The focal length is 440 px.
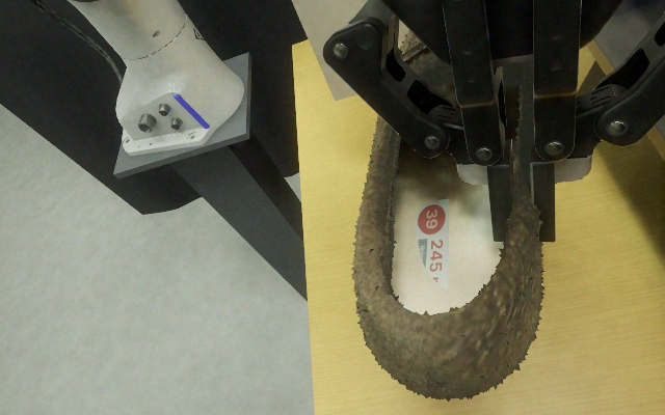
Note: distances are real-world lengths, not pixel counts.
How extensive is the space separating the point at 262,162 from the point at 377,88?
0.74 metres

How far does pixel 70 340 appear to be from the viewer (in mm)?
1538

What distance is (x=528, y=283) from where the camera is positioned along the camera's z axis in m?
0.16

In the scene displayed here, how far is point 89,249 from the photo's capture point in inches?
69.08

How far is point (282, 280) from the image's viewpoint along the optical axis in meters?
1.40

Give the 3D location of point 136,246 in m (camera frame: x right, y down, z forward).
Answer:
(-0.745, 0.148, 1.681)

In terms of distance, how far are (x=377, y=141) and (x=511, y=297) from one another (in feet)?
0.34

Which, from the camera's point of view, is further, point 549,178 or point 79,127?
point 79,127

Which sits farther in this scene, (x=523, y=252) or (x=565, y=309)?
(x=565, y=309)

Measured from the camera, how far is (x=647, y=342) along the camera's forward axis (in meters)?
0.37

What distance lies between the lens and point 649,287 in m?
0.39

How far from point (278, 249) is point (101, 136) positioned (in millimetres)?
753

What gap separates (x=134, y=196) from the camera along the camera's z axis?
1645 mm

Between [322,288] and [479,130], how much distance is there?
14.34 inches

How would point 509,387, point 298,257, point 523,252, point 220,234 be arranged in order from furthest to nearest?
point 220,234 → point 298,257 → point 509,387 → point 523,252

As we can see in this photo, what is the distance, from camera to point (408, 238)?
22.1cm

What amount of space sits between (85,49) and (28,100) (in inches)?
10.53

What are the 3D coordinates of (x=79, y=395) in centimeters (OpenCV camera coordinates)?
(-80.5, 60.0, 140.6)

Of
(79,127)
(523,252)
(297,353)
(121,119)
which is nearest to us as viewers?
(523,252)

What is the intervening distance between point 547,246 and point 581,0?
1.191 feet

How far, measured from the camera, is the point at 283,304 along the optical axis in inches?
53.10

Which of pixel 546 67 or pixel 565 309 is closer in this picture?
pixel 546 67

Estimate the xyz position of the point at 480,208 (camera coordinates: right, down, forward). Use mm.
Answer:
(73, 0, 219)
